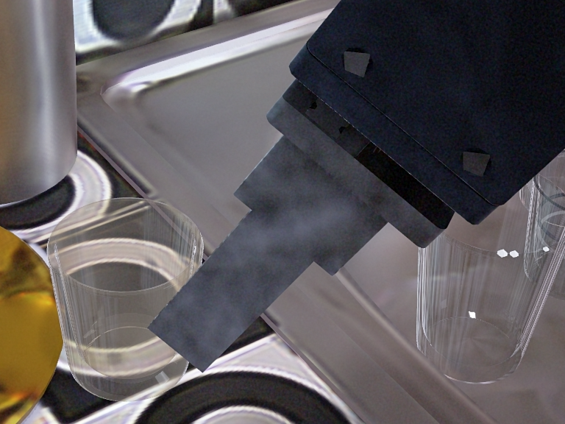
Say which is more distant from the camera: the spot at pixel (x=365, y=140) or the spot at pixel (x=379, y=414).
spot at pixel (x=379, y=414)

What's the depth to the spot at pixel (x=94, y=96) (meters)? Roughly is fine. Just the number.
0.65

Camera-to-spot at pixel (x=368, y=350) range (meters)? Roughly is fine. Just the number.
0.52

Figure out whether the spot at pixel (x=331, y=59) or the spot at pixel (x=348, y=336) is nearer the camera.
spot at pixel (x=331, y=59)

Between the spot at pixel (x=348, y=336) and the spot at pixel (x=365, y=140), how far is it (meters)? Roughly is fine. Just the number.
0.30

